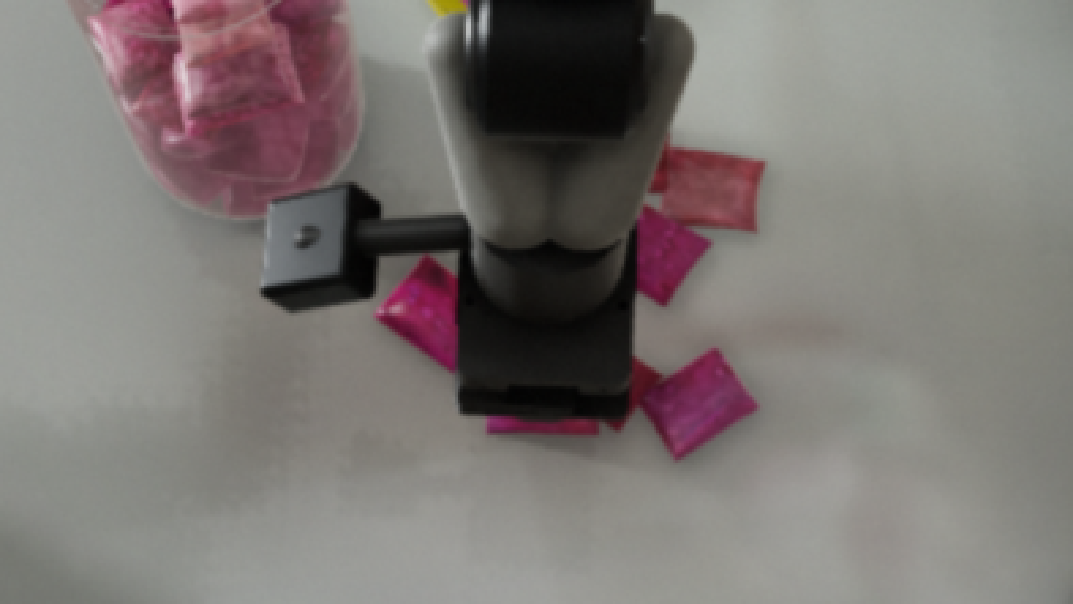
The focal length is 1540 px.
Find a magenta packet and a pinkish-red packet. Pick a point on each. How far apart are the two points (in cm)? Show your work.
Magenta packet: at (676, 398), depth ≈ 71.6 cm
Pinkish-red packet: at (725, 183), depth ≈ 74.6 cm
Difference in the image plane ≈ 10.9 cm
Depth difference = 74.6 − 71.6 = 3.0 cm
Total distance = √(difference in the image plane² + depth difference²) = √(10.9² + 3.0²) = 11.3 cm
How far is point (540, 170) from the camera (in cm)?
51.6
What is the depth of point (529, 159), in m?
0.513
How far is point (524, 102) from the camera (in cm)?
48.3
